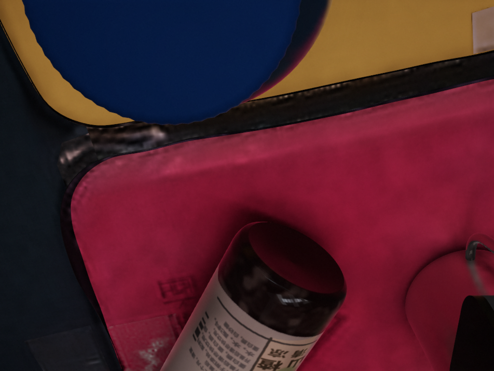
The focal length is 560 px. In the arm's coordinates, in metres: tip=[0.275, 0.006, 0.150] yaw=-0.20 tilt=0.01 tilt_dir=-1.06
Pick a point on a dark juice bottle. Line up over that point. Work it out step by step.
Dark juice bottle: pixel (296, 289)
Spot straight below the gripper: (232, 58)
Error right in the image ≈ 0.031 m
Error up in the image ≈ -0.097 m
Image right, in the arm's axes = (cos(yaw), sin(yaw)) = (cos(-0.20), sin(-0.20)) = (0.980, -0.199)
Image up, in the arm's axes = (-sin(yaw), cos(yaw)) = (0.199, 0.980)
Move = error right * image right + error up * image up = 0.031 * (0.980, -0.199) + (-0.097) * (0.199, 0.980) = (0.011, -0.101) m
Goal = tip + move = (0.275, 0.006) + (0.011, -0.101) = (0.286, -0.095) m
Distance to move = sqrt(0.011^2 + (-0.101)^2) = 0.102 m
Lined up already (within 0.02 m)? 0.102 >= 0.02, so no
